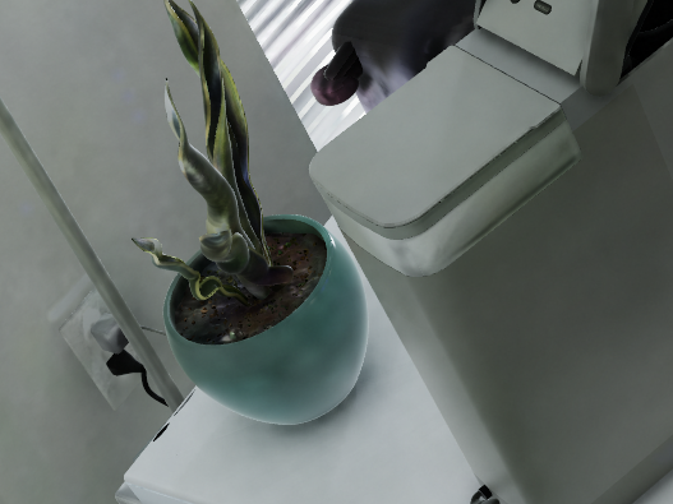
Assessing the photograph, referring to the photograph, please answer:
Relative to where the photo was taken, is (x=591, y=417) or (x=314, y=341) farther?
(x=314, y=341)

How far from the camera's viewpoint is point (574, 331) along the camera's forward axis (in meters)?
1.36

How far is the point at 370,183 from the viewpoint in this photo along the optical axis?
1304 mm

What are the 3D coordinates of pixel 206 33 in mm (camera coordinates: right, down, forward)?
(-84, -142, 1495)

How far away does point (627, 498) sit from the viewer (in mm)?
1442

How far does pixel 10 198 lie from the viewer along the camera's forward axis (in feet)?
6.76

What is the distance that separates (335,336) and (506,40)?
0.990 ft

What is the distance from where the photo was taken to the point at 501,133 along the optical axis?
4.229 ft

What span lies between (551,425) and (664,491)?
0.372 ft

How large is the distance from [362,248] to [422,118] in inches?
3.27

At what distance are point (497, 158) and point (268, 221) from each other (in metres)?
0.39

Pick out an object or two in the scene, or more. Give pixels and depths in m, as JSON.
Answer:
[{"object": "snake plant", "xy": [239, 342], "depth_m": 1.554}, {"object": "gray coffee maker", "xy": [511, 184], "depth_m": 1.292}]

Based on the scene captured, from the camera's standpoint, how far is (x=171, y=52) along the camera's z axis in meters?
2.18

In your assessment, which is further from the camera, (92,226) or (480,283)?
(92,226)

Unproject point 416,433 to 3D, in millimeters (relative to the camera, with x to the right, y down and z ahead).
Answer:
(56, 125, 1579)

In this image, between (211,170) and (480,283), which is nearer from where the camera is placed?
(480,283)

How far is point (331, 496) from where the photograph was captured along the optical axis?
1568 millimetres

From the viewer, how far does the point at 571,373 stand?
1373 mm
